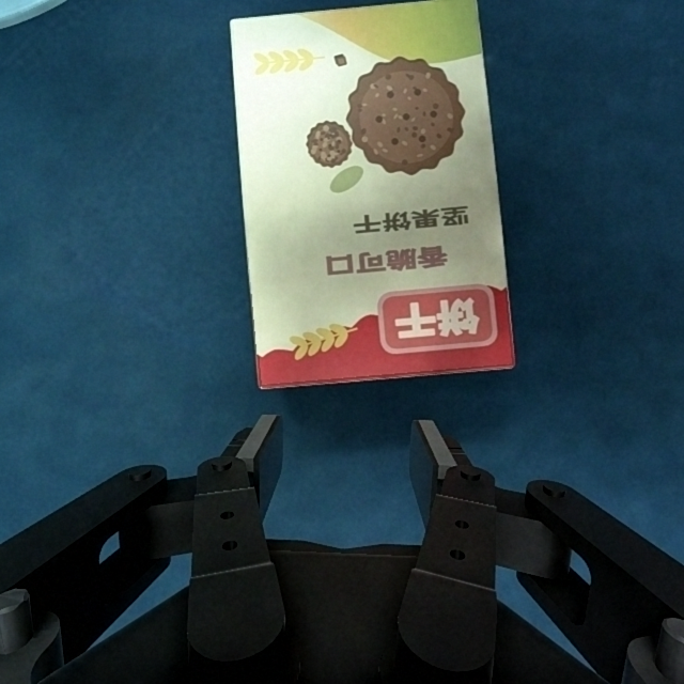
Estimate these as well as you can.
> Would you say pixel x=488, y=541 is behind the small food box located at x=388, y=274, depth-wise, from the camera's view? Format: JSON
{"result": false}
> Would you say pixel x=451, y=471 is behind pixel x=184, y=626, depth-wise, from the camera's view? Format: JSON
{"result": true}
> Would you say pixel x=325, y=594 is behind pixel x=539, y=581, depth-wise, from the camera's view? Format: JSON
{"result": false}
> please estimate depth for pixel x=267, y=500
(Unit: meters) Format: JSON
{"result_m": 0.131}
> How far into the scene is pixel x=428, y=440, counting from the camera in meters? Format: JSON
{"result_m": 0.131}
